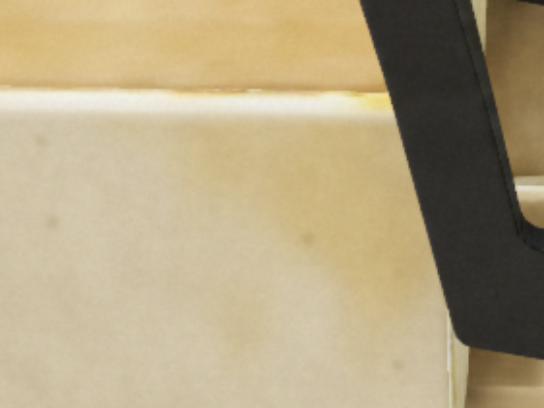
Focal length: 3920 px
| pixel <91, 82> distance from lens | 471 mm |
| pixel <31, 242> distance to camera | 477 mm |
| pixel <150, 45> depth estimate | 480 mm |
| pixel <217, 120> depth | 467 mm |
